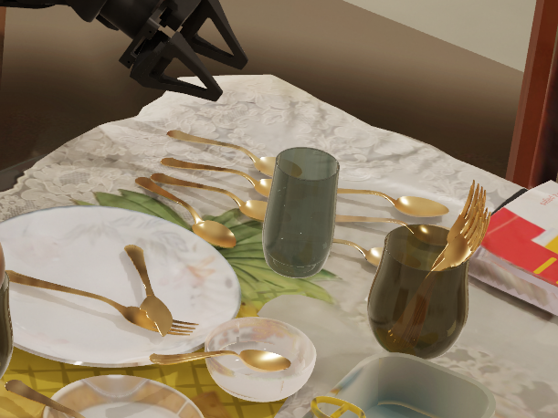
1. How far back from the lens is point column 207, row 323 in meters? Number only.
2.62
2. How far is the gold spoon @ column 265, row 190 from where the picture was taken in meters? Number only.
2.85
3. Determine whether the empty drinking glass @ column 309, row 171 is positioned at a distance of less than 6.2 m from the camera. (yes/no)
Yes
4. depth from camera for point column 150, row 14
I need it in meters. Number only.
2.81
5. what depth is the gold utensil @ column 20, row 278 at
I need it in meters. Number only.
2.65
